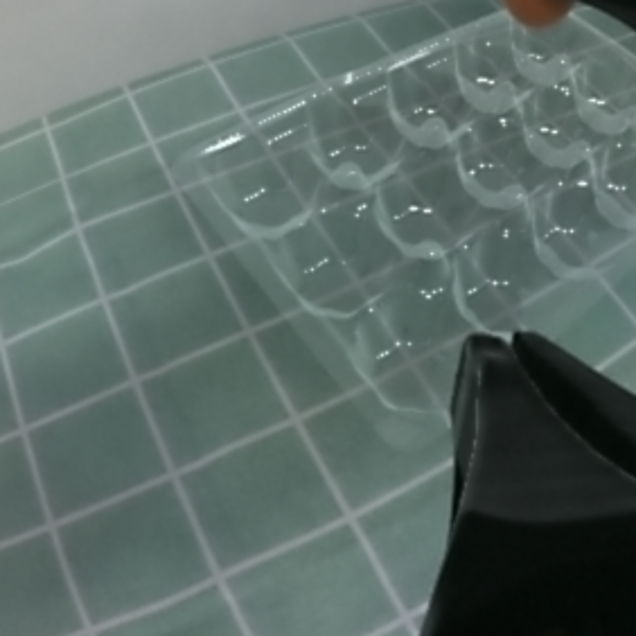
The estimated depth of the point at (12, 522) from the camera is 0.184m.
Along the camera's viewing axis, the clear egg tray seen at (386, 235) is 0.220m out.
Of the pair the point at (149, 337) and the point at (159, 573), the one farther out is the point at (149, 337).
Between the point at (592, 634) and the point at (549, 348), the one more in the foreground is the point at (592, 634).
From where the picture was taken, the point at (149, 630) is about 0.170m away.
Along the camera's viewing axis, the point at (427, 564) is 0.183m out.
